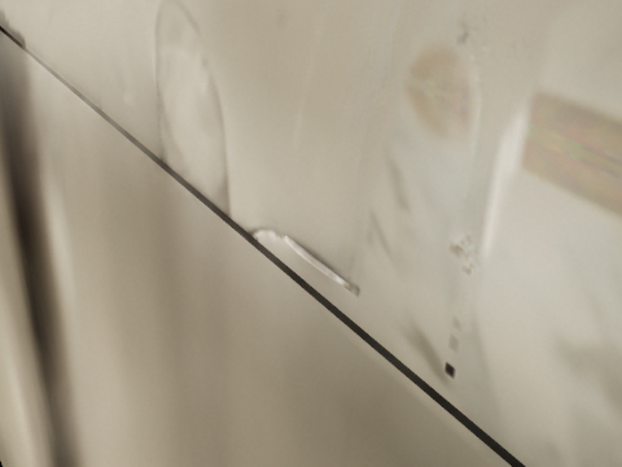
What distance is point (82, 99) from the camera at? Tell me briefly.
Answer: The scene depth at point (82, 99) is 44.4 cm.
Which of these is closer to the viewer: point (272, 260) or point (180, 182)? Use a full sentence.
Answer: Point (272, 260) and point (180, 182) differ in depth, and the closer of them is point (272, 260).
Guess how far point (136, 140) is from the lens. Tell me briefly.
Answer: The z-distance from the camera to point (136, 140) is 39.3 cm.
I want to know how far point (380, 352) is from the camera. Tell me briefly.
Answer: By my estimate, point (380, 352) is 24.8 cm from the camera.
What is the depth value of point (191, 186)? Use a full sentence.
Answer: The estimated depth of point (191, 186) from the camera is 34.9 cm.
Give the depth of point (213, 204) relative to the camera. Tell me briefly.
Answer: The depth of point (213, 204) is 33.4 cm.
